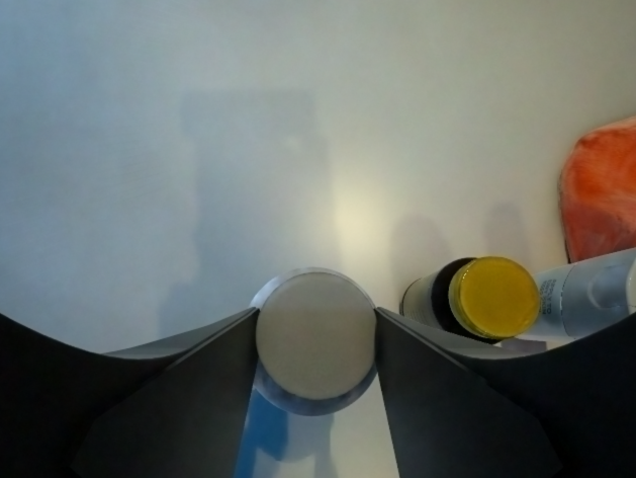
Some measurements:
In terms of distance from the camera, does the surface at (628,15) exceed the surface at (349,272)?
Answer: yes
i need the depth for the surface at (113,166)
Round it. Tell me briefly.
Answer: Looks like 31 cm.
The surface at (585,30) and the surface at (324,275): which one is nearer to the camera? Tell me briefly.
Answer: The surface at (324,275) is nearer the lens.
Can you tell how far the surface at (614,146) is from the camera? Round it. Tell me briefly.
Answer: Its depth is about 29 cm.
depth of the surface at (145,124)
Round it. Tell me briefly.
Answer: Looks like 32 cm.
